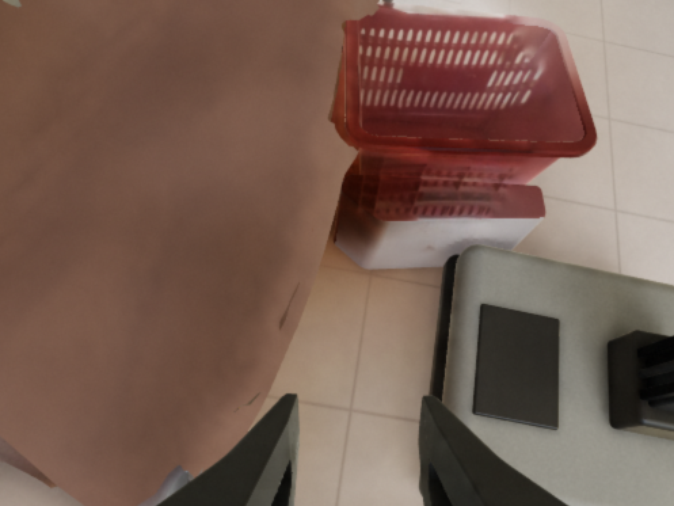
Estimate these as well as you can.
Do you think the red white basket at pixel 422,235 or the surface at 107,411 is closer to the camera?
the surface at 107,411
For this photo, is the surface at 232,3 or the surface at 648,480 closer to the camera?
the surface at 232,3
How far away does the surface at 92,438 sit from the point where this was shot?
16.7 cm
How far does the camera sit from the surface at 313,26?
25.8 cm
